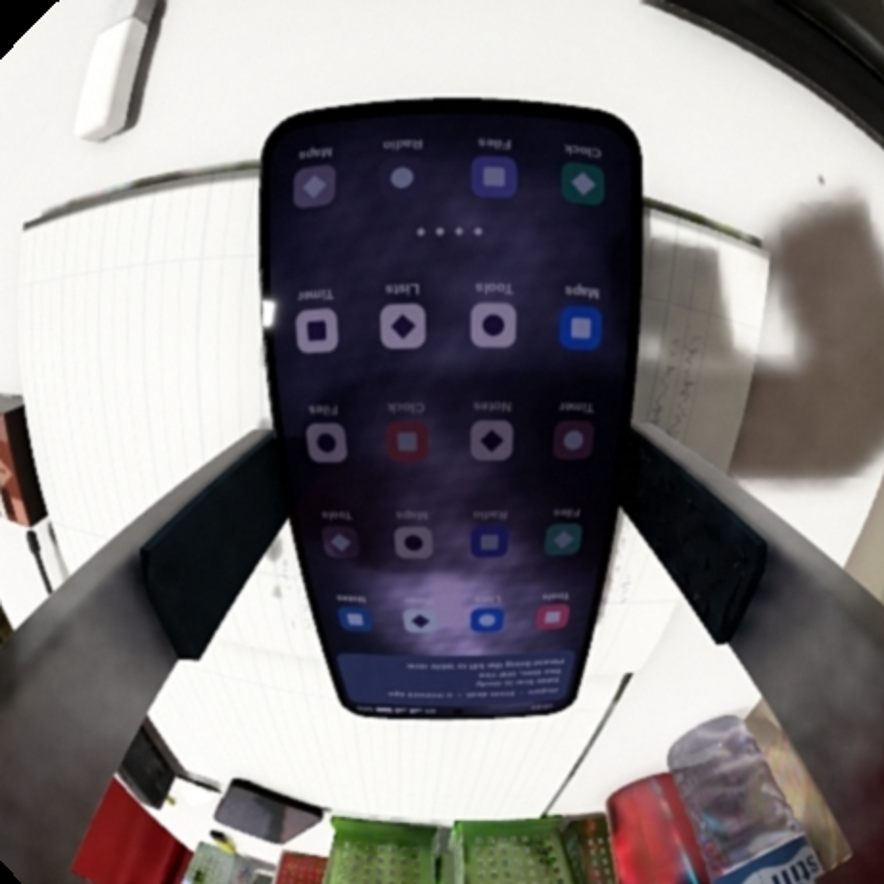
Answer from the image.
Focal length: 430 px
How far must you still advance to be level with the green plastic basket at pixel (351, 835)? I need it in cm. Estimated 2.7 cm.
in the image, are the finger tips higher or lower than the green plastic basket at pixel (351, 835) The finger tips are higher in the image.
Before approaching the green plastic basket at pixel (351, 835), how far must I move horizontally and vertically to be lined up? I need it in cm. Go 9.0 cm left and 32.9 cm down.
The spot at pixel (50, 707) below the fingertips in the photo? Yes.
